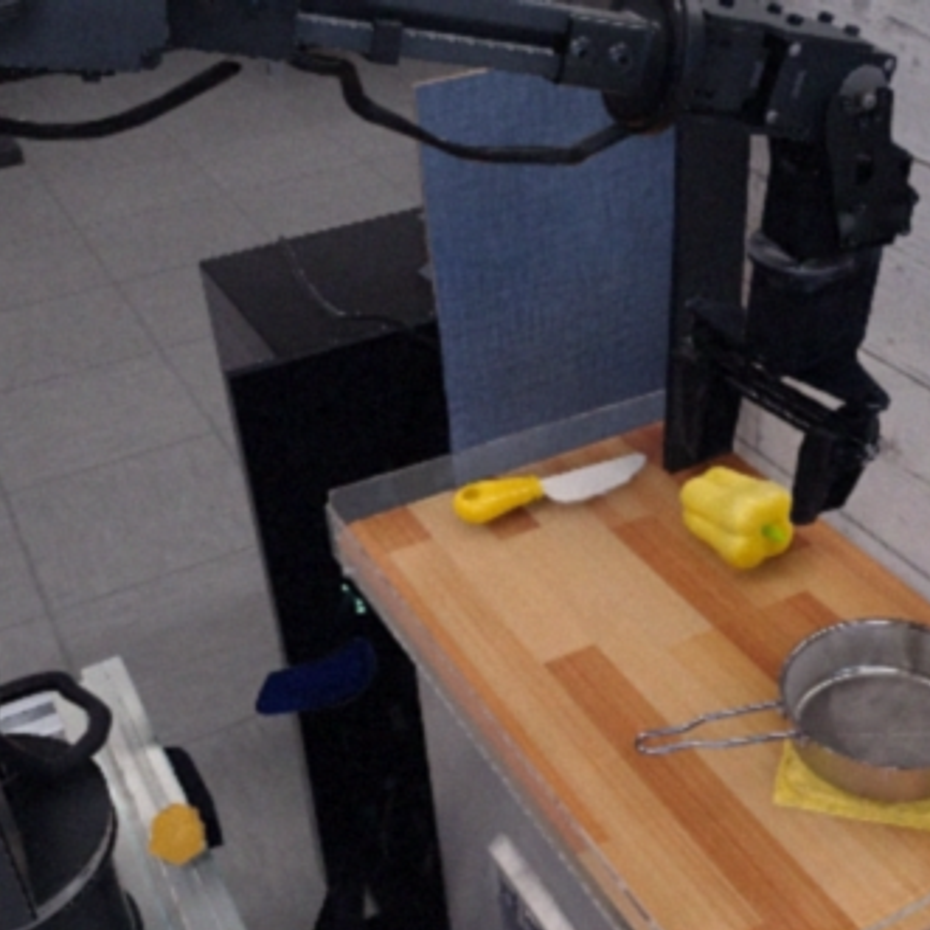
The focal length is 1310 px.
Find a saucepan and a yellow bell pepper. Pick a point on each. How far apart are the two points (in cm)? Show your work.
Saucepan: at (849, 729), depth ≈ 61.4 cm
Yellow bell pepper: at (740, 515), depth ≈ 70.3 cm
Difference in the image plane ≈ 10.8 cm
Depth difference = 70.3 - 61.4 = 8.9 cm
Straight-line distance = √(difference in the image plane² + depth difference²) = √(10.8² + 8.9²) = 14.0 cm
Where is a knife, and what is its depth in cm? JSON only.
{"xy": [577, 481], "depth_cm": 79.6}
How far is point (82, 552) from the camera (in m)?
1.685
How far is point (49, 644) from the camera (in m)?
1.536
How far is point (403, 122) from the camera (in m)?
0.403
